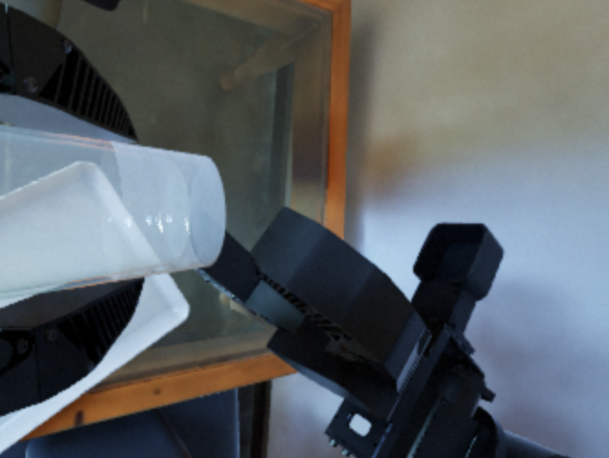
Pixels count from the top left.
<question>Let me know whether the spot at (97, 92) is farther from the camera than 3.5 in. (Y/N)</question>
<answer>Y</answer>
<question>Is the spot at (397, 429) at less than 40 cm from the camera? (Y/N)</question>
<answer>Y</answer>
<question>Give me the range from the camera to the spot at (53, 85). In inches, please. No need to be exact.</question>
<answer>Looks like 5 in.</answer>
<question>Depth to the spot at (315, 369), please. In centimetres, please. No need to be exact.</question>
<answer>Around 20 cm.</answer>
